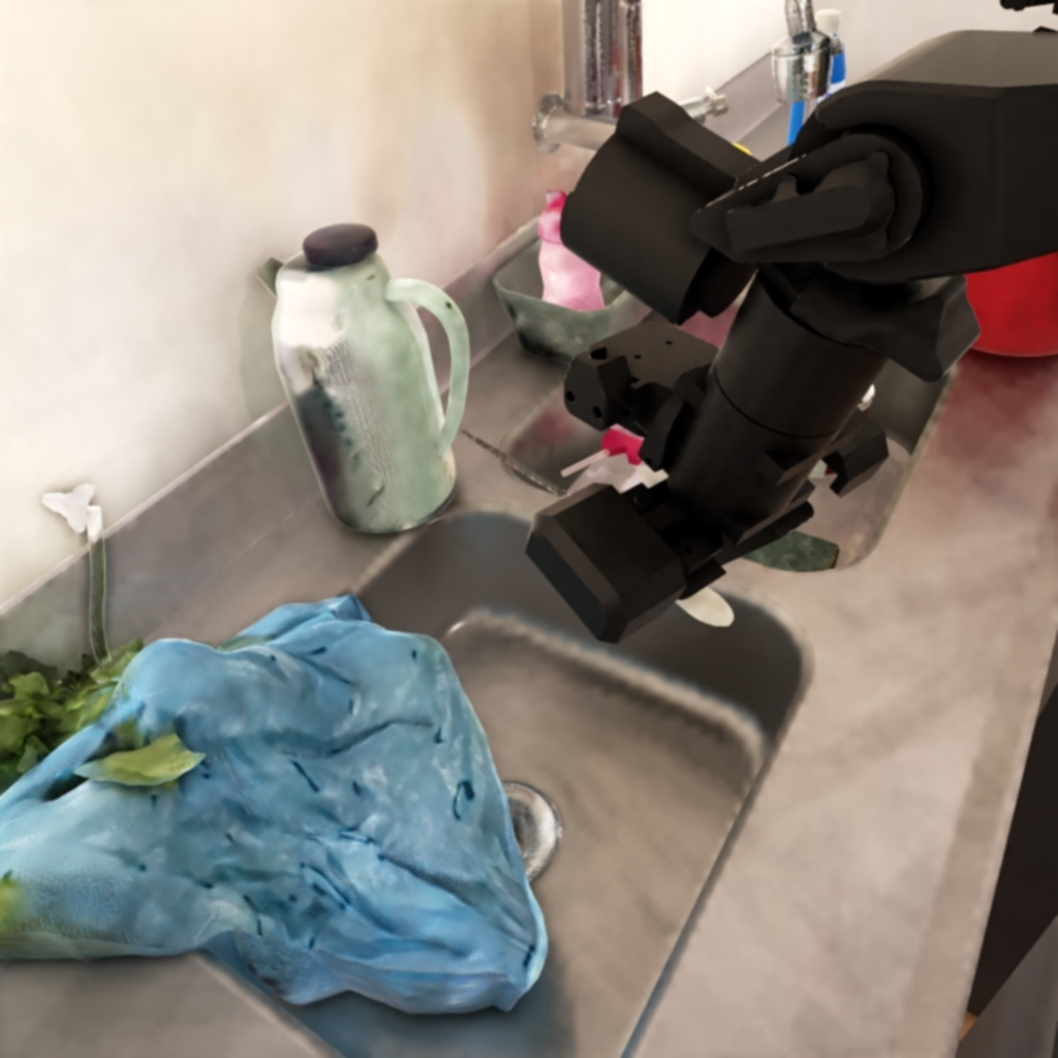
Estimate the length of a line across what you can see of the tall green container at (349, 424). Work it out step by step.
Real size ≈ 13.6 cm
Edge pixels: (290, 403), (468, 365)
Size in pixels = √((468 - 290)² + (403 - 365)²) = 182 px
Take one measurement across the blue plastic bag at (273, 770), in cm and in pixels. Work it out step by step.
Real size ≈ 24.7 cm
Edge pixels: (273, 610), (273, 993)
Size in pixels = 993 - 610 = 383 px
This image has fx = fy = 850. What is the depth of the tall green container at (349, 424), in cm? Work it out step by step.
Depth = focal length × real size / size in pixels = 850 × 13.6 / 182 = 63.5 cm
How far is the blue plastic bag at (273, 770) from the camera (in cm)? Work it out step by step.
Depth = focal length × real size / size in pixels = 850 × 24.7 / 383 = 54.8 cm
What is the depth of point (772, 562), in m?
0.804
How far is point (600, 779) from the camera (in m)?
0.678
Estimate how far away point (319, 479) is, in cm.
69.3
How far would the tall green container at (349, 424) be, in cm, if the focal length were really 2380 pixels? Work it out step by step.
Depth = focal length × real size / size in pixels = 2380 × 13.6 / 182 = 177.8 cm
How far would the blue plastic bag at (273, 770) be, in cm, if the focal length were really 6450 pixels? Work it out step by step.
Depth = focal length × real size / size in pixels = 6450 × 24.7 / 383 = 416.0 cm
